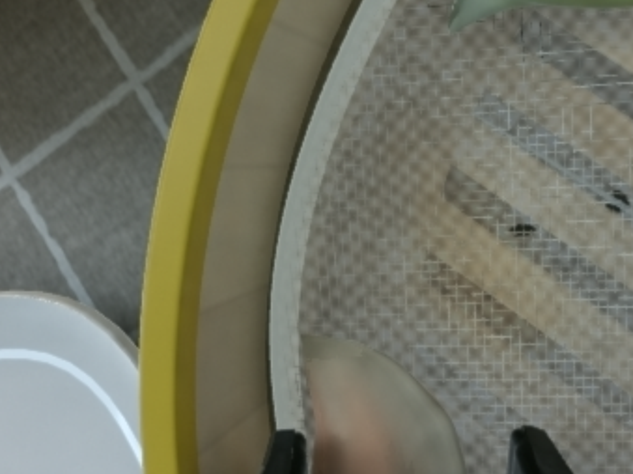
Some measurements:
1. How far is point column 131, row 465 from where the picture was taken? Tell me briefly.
Approximately 181 millimetres.
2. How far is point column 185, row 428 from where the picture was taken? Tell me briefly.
Approximately 115 millimetres.
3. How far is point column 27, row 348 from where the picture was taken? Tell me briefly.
Approximately 181 millimetres.
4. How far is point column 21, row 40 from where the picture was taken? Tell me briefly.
Approximately 194 millimetres.
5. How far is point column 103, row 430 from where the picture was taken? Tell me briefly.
Approximately 182 millimetres.
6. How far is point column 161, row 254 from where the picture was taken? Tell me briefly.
Approximately 111 millimetres.
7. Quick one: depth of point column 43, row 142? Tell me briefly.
It's roughly 195 millimetres from the lens.
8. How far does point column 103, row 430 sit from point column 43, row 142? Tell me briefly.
Best guess: 68 millimetres.
